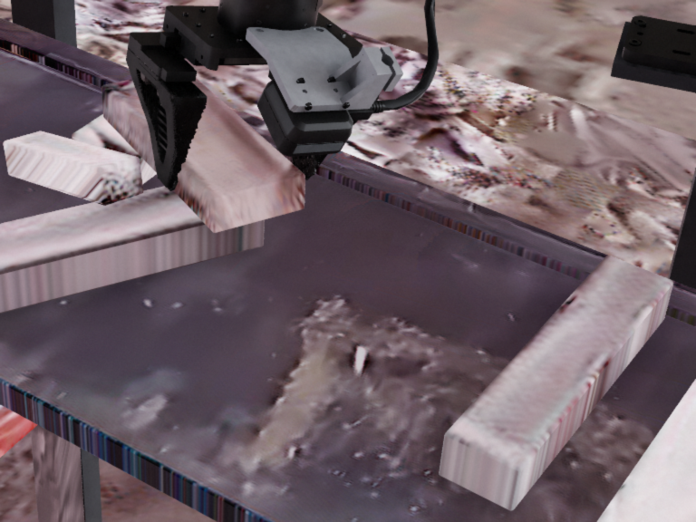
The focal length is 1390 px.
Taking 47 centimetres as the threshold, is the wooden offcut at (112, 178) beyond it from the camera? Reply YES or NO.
YES.
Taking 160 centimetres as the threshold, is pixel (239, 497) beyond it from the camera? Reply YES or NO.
NO.
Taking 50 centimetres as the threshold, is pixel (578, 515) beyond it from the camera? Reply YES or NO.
YES.
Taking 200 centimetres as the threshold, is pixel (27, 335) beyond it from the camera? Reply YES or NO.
NO.
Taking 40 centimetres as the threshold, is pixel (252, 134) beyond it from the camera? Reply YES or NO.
YES.
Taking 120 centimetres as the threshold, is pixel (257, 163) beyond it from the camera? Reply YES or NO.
NO.
